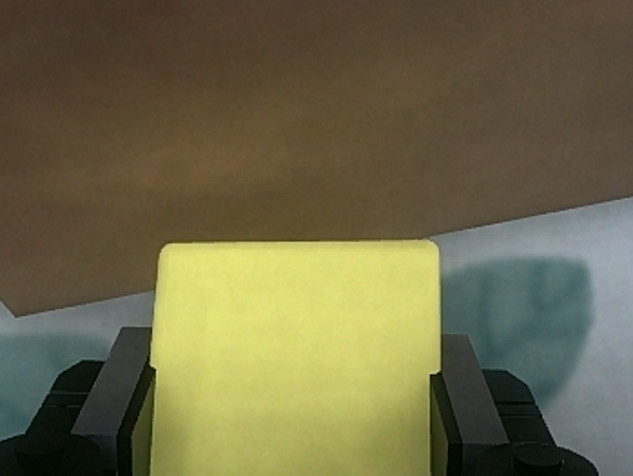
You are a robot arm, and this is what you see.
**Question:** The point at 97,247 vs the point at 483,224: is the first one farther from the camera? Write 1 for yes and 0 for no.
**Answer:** 0

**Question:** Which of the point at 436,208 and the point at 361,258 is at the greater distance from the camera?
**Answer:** point at 436,208

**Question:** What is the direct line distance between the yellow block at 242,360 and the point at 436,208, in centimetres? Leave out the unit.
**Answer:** 4.7

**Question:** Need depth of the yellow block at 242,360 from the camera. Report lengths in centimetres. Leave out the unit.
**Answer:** 14.2

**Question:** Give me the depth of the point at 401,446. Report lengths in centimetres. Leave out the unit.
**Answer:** 14.0

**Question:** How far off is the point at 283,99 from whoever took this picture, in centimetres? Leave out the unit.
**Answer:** 12.4

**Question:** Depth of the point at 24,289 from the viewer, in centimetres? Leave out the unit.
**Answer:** 17.0

